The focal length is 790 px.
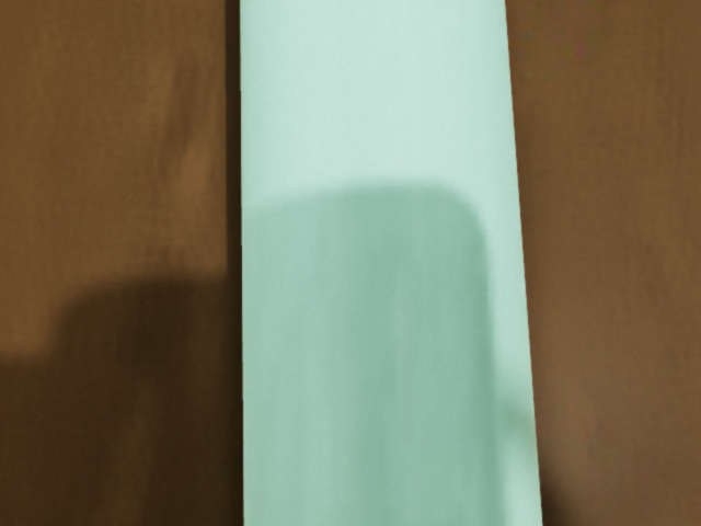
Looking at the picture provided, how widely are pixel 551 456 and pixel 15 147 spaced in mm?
89

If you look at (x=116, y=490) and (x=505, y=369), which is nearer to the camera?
(x=505, y=369)

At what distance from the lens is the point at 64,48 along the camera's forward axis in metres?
0.120

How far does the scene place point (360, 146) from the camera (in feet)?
0.246

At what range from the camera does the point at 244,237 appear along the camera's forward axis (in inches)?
3.31

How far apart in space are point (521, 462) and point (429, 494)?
0.037 ft

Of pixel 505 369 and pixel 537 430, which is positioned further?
pixel 537 430

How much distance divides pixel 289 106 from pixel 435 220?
1.9 centimetres

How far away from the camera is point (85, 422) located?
0.352ft

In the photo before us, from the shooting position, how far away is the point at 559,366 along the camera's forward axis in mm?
109

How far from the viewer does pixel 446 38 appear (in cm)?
7.8

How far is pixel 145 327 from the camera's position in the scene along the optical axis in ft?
0.362

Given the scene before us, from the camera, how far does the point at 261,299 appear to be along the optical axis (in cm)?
7.9

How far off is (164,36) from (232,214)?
0.030 metres

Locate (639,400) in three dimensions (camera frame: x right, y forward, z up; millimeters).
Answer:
(40, 108, -19)

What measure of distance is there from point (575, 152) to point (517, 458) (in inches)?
2.22

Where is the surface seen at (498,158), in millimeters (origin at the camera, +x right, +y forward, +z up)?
(15, 81, 11)

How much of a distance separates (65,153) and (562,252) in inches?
2.92

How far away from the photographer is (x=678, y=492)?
105mm

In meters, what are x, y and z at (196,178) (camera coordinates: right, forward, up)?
(-0.023, 0.115, 0.012)

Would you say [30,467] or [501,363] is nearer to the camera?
[501,363]
